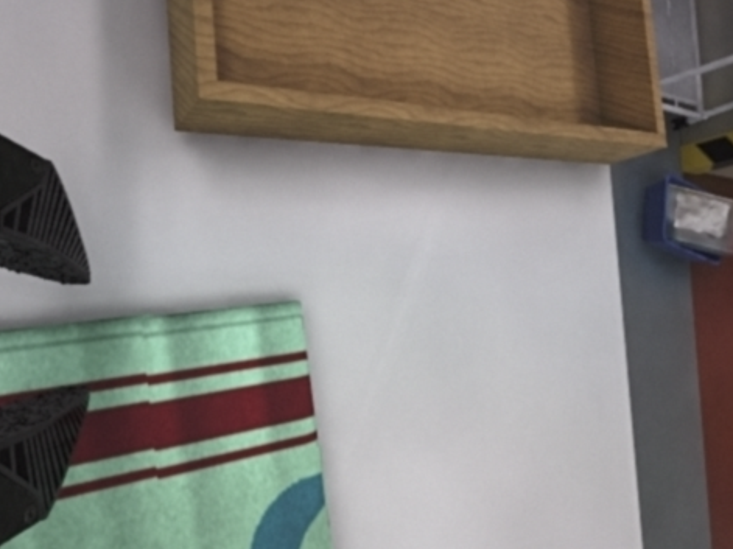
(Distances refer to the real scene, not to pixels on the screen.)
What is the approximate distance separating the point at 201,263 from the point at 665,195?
5.876 ft

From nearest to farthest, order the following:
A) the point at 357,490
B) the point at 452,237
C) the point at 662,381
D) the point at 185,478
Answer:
the point at 185,478
the point at 357,490
the point at 452,237
the point at 662,381

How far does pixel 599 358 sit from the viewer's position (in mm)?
388

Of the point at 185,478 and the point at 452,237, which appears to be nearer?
the point at 185,478

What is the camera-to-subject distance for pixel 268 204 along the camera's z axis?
268 mm

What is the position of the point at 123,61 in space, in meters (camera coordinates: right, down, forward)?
(-0.107, -0.094, 0.236)

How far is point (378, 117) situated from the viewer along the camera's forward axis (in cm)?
26.1

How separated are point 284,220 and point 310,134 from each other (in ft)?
0.142

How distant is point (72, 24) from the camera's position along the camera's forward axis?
226 millimetres

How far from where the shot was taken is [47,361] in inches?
7.84

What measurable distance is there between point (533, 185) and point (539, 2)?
0.394 ft

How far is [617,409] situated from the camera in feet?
1.287

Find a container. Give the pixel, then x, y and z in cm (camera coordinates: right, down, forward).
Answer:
(701, 238), at (96.6, -10.3, 183.1)

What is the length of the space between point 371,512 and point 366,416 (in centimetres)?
4.8

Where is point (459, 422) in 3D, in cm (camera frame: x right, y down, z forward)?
(4.9, 8.2, 32.0)

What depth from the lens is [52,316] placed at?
0.210m

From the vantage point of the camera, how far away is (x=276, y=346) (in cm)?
25.3

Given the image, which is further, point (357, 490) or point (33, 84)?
point (357, 490)
